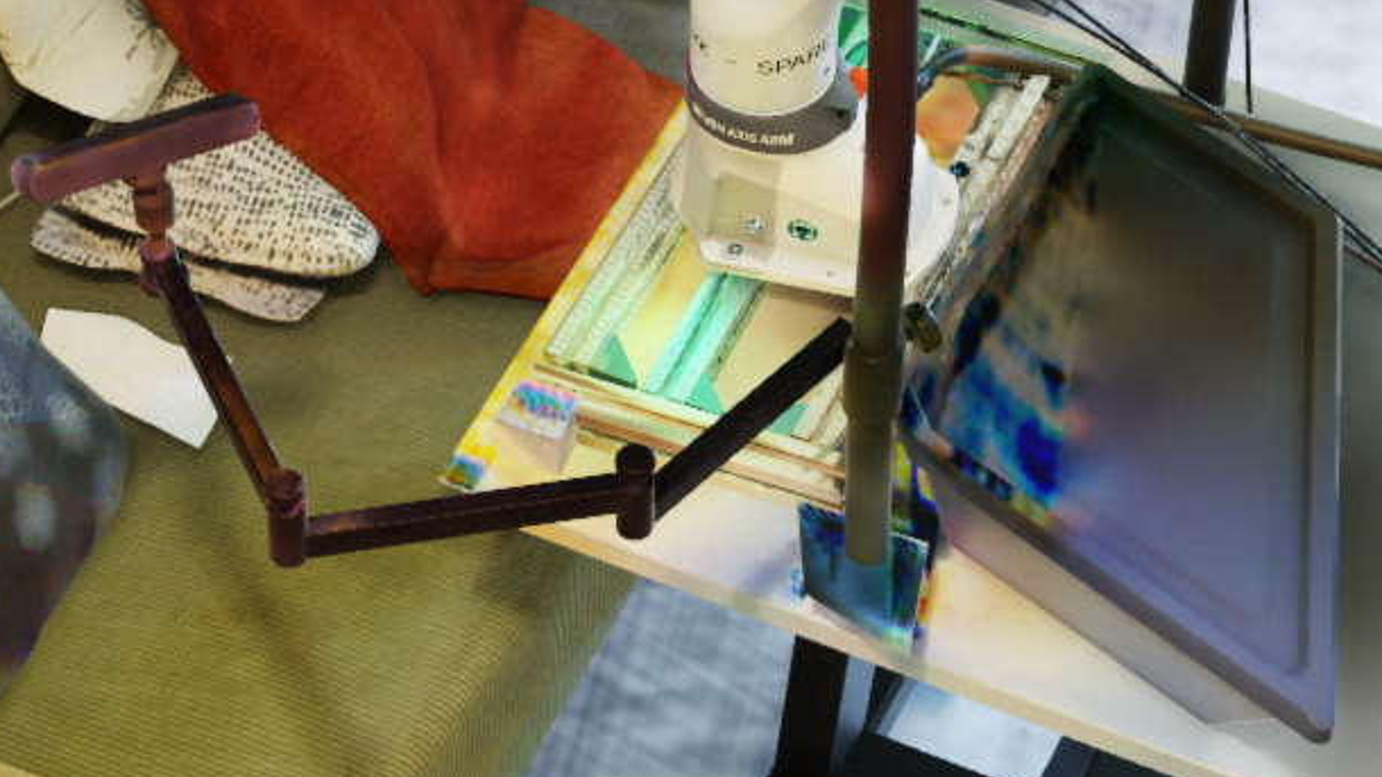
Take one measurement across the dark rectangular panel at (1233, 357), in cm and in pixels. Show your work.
Actual span ≈ 36.6 cm
Edge pixels: (1063, 624), (1329, 208)
Apparent span = √((1329 − 1063)² + (624 − 208)²) = 494 px
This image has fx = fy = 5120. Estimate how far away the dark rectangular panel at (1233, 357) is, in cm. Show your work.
Distance from the camera = focal length × actual span / apparent span = 5120 × 36.6 / 494 = 379.3 cm
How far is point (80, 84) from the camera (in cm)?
431.0
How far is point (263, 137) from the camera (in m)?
4.293
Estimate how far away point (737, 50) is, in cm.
377.8
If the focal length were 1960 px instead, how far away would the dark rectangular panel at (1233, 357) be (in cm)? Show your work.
Distance from the camera = focal length × actual span / apparent span = 1960 × 36.6 / 494 = 145.2 cm
